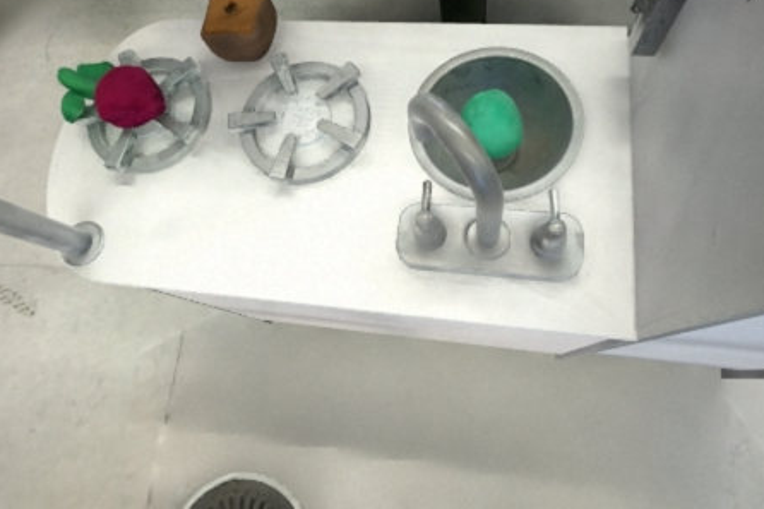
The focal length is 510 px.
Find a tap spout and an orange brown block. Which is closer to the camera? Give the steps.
Tap spout: at (487, 184), depth ≈ 31.5 cm
Orange brown block: at (232, 19), depth ≈ 50.2 cm
Comparison: 31.5 < 50.2
Closer: tap spout
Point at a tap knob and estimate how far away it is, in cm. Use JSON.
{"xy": [552, 240], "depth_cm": 39.3}
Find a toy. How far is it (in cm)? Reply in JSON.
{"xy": [127, 95], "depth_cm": 48.0}
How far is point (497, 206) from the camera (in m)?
0.33
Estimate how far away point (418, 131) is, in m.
0.37
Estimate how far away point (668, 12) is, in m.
0.37
